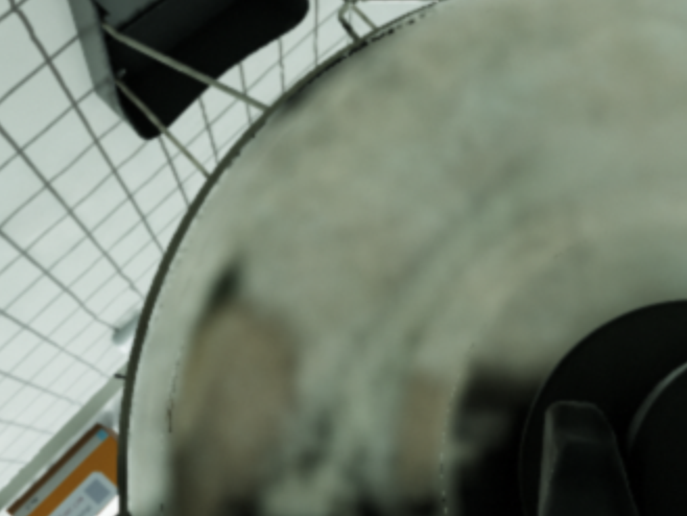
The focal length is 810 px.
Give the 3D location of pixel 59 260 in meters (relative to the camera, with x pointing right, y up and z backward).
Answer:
(-0.200, -0.002, -0.592)

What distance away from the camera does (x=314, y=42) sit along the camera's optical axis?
671 mm

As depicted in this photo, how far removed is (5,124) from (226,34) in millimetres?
144

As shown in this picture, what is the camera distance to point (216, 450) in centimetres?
14.0

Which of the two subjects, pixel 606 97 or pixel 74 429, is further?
pixel 74 429

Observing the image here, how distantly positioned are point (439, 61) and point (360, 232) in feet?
0.12

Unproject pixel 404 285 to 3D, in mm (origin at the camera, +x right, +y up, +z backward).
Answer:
(10, -5, -136)

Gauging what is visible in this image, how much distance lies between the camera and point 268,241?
0.478 ft

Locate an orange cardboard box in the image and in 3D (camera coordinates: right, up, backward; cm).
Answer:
[90, 473], at (-28.8, -24.6, -94.1)

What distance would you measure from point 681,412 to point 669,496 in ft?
0.03

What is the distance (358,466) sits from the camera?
0.13 metres

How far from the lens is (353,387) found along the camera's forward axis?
13.4 centimetres

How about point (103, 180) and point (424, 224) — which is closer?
point (424, 224)

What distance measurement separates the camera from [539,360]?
0.13m

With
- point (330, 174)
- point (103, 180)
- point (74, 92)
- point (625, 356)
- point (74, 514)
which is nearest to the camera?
point (625, 356)

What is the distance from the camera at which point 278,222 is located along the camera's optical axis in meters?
0.15

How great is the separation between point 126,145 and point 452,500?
46.5cm

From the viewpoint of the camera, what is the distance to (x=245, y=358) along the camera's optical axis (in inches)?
5.56
